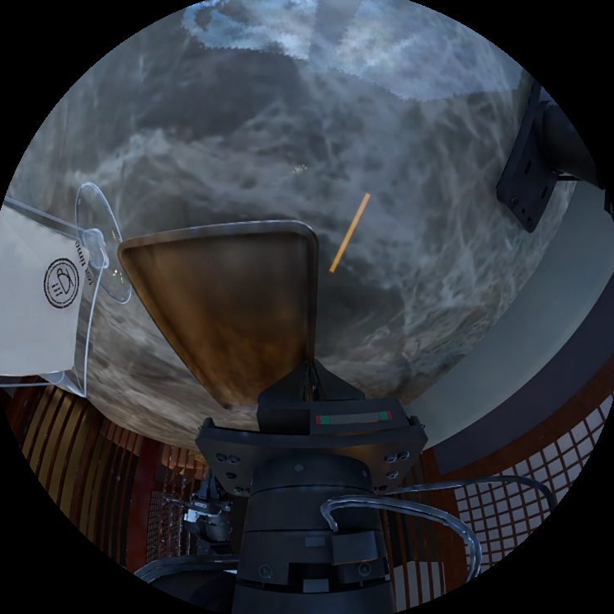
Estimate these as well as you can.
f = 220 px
camera depth of the brown tray located at (189, 282) - 0.117 m
viewer distance to the clear napkin holder located at (82, 262) - 0.101 m
less depth (pixel (198, 299) vs pixel (285, 548)) - pixel (285, 548)
pixel (266, 417) distance from lens - 0.094 m
the brown tray located at (189, 282) to pixel (286, 342) dist - 0.078 m
closer: pixel (286, 342) or pixel (290, 234) - pixel (290, 234)
distance the clear napkin holder located at (82, 262) to pixel (266, 417) - 0.171 m
3D dist pixel (229, 441) to pixel (198, 299) - 0.087 m
